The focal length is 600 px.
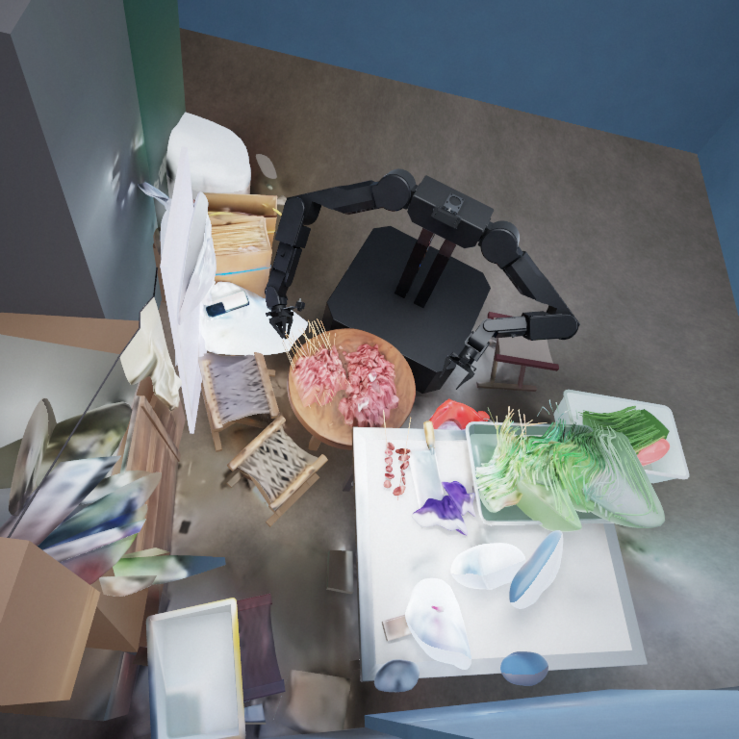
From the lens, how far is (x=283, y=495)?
2.12m

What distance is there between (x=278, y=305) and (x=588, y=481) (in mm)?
1226

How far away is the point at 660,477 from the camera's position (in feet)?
7.63

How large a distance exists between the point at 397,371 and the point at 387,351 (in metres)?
0.09

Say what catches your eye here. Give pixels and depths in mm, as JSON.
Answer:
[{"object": "woven stool", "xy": [273, 456], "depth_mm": 2171}, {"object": "white bag", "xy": [447, 639], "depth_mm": 1666}, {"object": "green onions", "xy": [605, 492], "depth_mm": 1884}]

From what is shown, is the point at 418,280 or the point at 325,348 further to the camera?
the point at 418,280

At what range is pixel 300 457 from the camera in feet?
7.22

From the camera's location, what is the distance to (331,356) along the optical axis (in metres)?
2.23

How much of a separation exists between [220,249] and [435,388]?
1076 mm

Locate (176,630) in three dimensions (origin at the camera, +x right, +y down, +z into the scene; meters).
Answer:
(-0.575, 0.779, 1.790)

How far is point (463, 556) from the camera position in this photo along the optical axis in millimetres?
1773

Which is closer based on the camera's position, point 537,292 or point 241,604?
point 241,604

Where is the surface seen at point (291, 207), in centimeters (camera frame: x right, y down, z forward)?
(-27.8, -57.4, 212.6)

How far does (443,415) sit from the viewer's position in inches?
96.97

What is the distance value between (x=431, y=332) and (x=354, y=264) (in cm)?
45.9

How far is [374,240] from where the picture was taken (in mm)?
2735

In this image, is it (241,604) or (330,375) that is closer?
(241,604)

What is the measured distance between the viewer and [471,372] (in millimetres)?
2073
